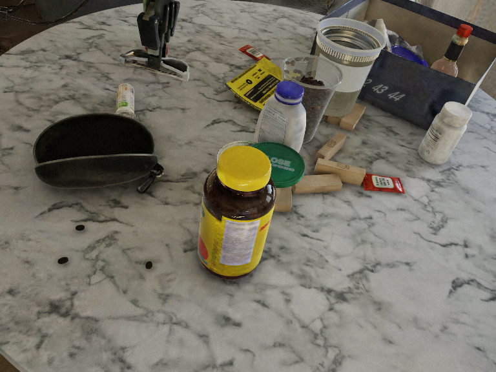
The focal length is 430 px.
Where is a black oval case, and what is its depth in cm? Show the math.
Pixel: (90, 144)
Edge pixels: (33, 146), (157, 155)
Size in pixels = √((157 - 33)² + (155 - 146)²) = 124 px
Physical size ≈ 16.9 cm
Depth = focal length × physical size / size in pixels = 430 × 16.9 / 124 = 58.6 cm
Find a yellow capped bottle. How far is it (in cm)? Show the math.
Pixel: (241, 248)
Edge pixels: (200, 219), (267, 231)
Size in pixels = √((267 - 200)² + (231 - 219)²) = 68 px
Physical size ≈ 7.7 cm
Depth = focal length × physical size / size in pixels = 430 × 7.7 / 68 = 48.7 cm
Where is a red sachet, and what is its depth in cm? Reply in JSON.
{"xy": [387, 183], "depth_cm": 68.7}
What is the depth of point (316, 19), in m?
1.114
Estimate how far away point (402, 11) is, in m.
0.987
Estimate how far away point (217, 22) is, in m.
1.025
